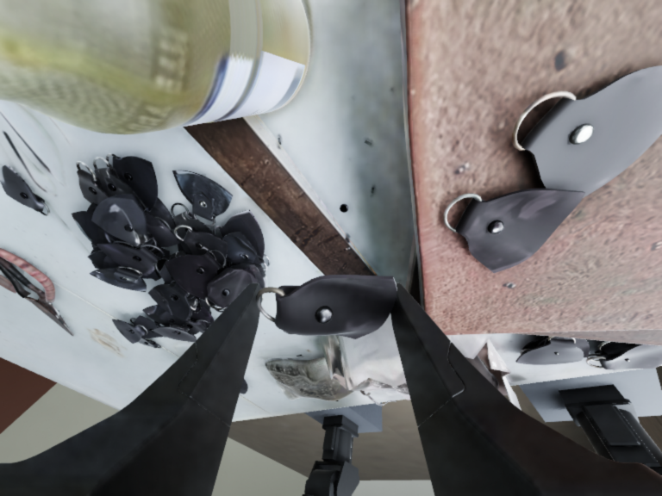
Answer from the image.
How far forward along the gripper's pointing direction does the dark grey leather fob @ 13,189 sit relative to the gripper's fingertips?
The dark grey leather fob @ 13,189 is 190 millimetres ahead.
If the end effector travels 98 millimetres straight along where it's pointed, does it stop short of the dark brown flat strip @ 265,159? Reply YES or NO.
YES
gripper has to go right for the dark brown flat strip? Reply YES or NO.
NO
Is the dark grey leather fob @ 13,189 left or right of the gripper, and by how much?
Close to 395 millimetres to the left.
